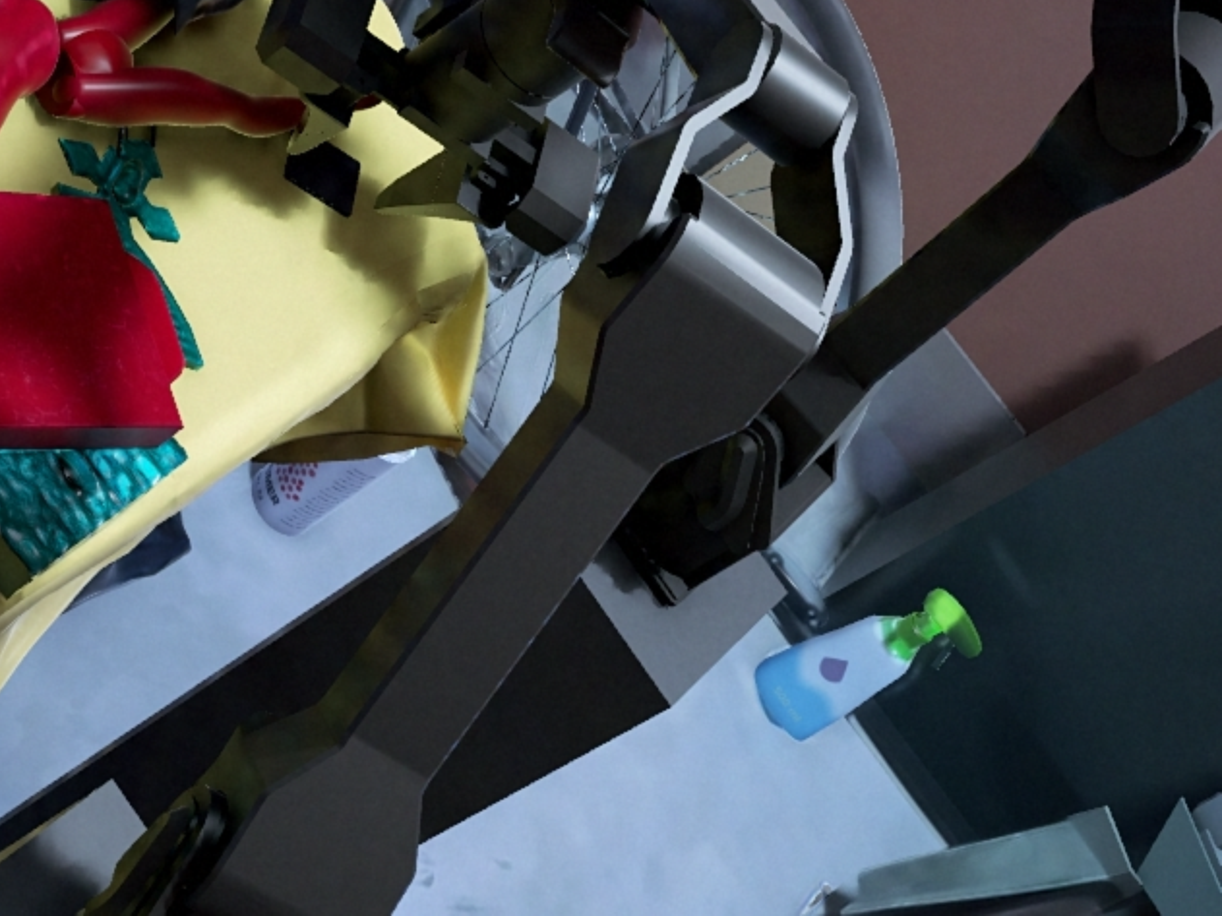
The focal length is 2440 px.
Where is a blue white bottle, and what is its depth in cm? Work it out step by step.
Pixel: (860, 659)
Opposite edges: (819, 636), (859, 704)
Size in pixels = √((859 - 819)² + (704 - 636)²) = 79 px
Actual size ≈ 7.9 cm
Distance from the camera = focal length · actual size / size in pixels = 2440 · 7.9 / 79 = 244.0 cm
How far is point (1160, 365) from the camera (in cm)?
247.1
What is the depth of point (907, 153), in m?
2.73
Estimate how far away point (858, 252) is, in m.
1.93
